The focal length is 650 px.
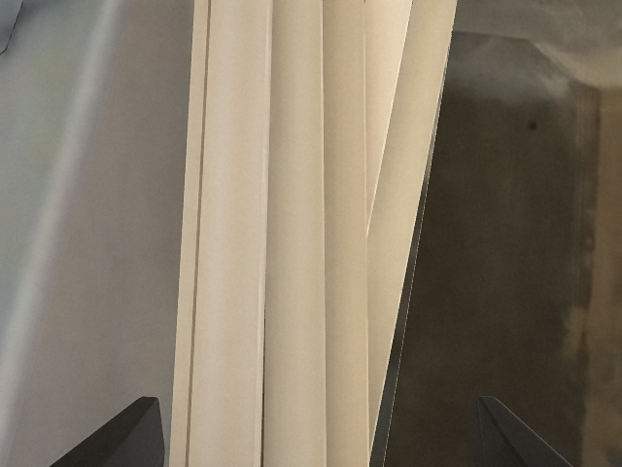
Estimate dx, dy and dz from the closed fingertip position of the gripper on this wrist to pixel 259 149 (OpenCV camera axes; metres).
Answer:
(-0.015, -0.055, 0.067)

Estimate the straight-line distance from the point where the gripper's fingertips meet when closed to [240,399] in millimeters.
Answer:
57

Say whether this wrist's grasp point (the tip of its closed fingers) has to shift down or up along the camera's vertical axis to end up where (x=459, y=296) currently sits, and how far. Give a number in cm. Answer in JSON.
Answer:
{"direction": "down", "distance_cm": 7.5}

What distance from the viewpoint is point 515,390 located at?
1.084 meters

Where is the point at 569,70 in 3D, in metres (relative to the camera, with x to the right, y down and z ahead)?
(0.474, -0.299, 1.192)

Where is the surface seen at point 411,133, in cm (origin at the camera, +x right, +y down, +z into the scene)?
(3.7, -3.7, 24.0)

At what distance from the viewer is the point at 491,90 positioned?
1.186m

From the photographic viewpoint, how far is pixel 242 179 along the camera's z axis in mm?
176

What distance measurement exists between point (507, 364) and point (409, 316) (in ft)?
0.595

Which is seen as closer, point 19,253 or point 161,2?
point 19,253

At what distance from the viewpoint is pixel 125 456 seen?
0.092m

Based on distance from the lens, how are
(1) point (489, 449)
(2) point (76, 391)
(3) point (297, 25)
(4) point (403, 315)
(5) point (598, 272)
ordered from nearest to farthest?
(1) point (489, 449), (3) point (297, 25), (2) point (76, 391), (4) point (403, 315), (5) point (598, 272)

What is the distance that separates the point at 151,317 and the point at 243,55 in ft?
0.427

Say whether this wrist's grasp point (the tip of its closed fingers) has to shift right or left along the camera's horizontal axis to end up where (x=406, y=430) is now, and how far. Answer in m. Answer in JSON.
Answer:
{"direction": "right", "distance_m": 0.158}

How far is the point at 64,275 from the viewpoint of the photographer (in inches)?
10.78

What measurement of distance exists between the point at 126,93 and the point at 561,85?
42.00 inches

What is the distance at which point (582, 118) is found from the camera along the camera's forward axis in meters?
1.175

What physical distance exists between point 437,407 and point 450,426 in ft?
0.121

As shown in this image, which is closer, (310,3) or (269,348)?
(269,348)

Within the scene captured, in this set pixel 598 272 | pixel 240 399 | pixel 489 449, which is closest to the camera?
pixel 489 449

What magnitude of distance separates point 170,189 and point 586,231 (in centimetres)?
101.1

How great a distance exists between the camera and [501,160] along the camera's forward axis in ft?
3.808

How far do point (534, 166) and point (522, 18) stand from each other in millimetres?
287

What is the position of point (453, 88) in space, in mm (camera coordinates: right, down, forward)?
(261, -266, 1188)

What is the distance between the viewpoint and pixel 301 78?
7.78 inches

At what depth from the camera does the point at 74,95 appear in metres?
0.291

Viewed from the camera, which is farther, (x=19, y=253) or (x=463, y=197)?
(x=463, y=197)
